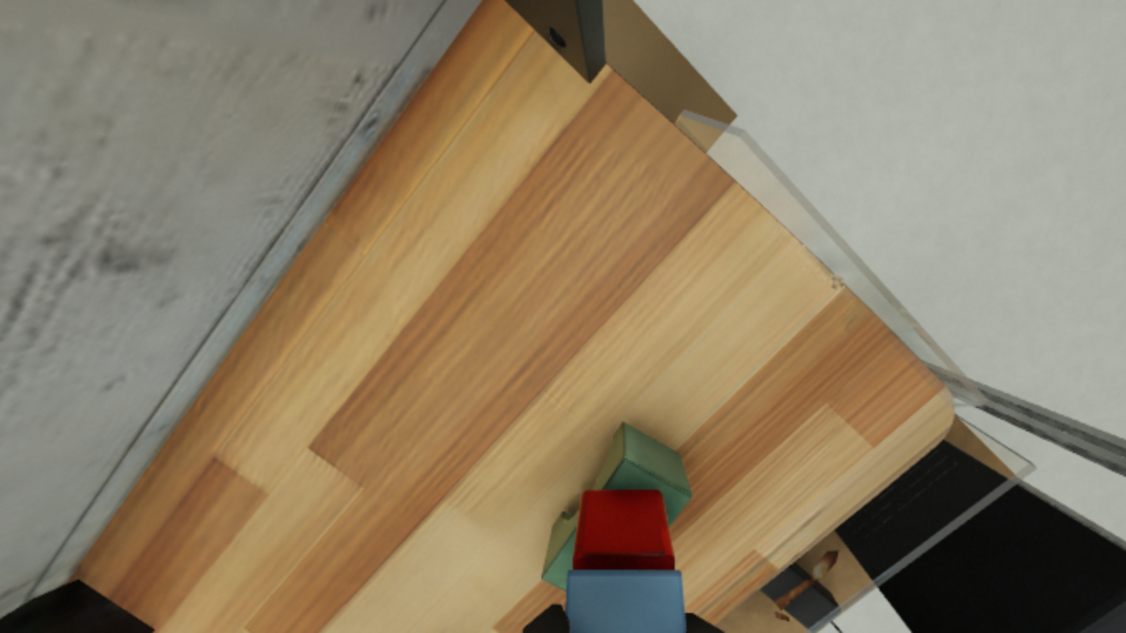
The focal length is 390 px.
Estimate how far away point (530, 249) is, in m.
0.149
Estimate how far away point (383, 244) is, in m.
0.149
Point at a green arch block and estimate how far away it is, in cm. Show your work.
Position in the image: (653, 462)
Edge pixels: (608, 455), (692, 496)
Span in pixels = √((692 - 608)² + (496 - 455)²) = 93 px
Physical span ≈ 3.3 cm
Distance from the camera = focal length · physical span / span in pixels = 390 · 3.3 / 93 = 13.8 cm
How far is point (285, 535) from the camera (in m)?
0.178
